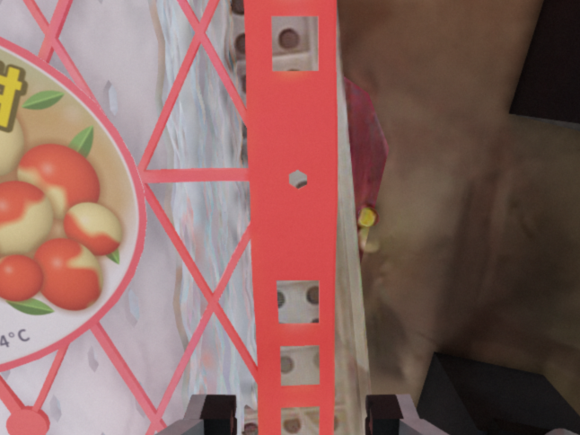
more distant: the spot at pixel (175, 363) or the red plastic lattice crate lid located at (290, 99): spot at pixel (175, 363)
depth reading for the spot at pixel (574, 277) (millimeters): 663
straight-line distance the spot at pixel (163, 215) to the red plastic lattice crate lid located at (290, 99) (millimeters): 53
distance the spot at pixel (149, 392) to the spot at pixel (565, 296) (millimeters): 605
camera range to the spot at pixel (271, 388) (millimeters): 187
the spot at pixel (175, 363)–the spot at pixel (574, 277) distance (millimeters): 601
